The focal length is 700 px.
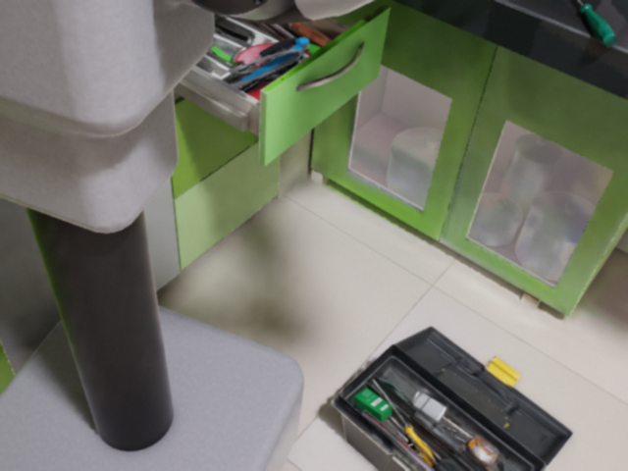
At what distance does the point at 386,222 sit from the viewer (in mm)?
1920

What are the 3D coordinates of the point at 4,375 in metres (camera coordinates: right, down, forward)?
(-0.609, 0.275, 1.373)

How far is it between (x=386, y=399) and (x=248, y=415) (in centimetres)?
33.1

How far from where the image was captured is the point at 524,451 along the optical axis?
134.3 cm

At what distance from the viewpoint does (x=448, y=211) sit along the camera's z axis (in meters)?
1.743

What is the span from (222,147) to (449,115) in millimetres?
521

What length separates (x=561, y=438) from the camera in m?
1.493

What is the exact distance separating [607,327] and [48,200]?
1447 mm

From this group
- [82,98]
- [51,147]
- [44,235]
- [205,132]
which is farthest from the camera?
[205,132]

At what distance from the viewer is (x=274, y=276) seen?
1.759 metres

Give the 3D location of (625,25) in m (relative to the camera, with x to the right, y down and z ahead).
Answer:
(0.468, -0.316, 1.049)

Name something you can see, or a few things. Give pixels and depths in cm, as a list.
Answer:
- small green box [381,412]: 138.4 cm
- green drawer [305,83]: 121.7 cm
- black toolbox [441,360]: 158.2 cm
- green handled screwdriver [590,16]: 102.5 cm

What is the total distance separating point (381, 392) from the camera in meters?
1.457

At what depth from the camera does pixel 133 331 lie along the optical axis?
36.55 inches

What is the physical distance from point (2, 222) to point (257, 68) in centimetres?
54.0

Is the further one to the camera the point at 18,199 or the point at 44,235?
the point at 44,235

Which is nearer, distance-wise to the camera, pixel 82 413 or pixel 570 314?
pixel 82 413

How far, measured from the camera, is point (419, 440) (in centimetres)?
136.1
